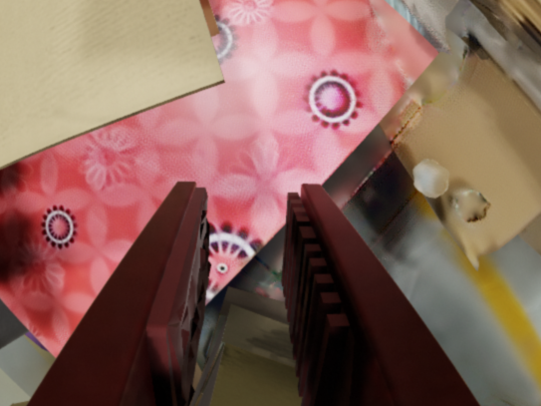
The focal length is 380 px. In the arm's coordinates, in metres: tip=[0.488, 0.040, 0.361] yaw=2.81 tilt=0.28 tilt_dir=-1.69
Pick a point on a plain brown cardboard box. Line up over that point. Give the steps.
Plain brown cardboard box: pixel (9, 5)
Going straight down, the gripper lands at: (260, 183)
Gap right in the image ~ -0.120 m
Gap up in the image ~ 0.095 m
Image right, in the arm's axes = (cos(yaw), sin(yaw)) = (cos(2.81), sin(2.81)) = (-0.946, 0.326)
Image up, in the arm's axes = (-sin(yaw), cos(yaw)) = (-0.326, -0.946)
Move = gap right * image right + gap up * image up = -0.120 * (-0.946, 0.326) + 0.095 * (-0.326, -0.946) = (0.083, -0.129) m
Goal = tip + move = (0.488, 0.040) + (0.083, -0.129) = (0.571, -0.089) m
Length of the move = sqrt(0.083**2 + (-0.129)**2) = 0.153 m
Lined up already (within 0.02 m)? 0.153 >= 0.02, so no
